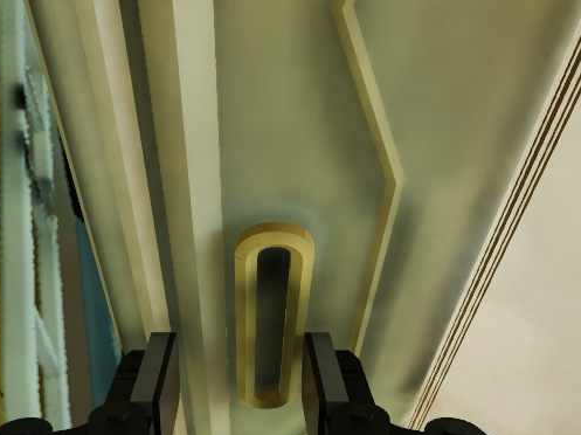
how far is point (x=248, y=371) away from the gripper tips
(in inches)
My estimate: 0.5 in.
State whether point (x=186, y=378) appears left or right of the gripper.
It's left for point (x=186, y=378).
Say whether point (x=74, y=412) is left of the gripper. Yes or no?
Yes
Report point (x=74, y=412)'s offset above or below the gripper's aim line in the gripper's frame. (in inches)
It's 0.8 in down in the gripper's frame.
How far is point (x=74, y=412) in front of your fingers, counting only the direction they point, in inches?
Point (x=74, y=412): 0.5 in.
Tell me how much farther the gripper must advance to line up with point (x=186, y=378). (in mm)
24 mm forward.
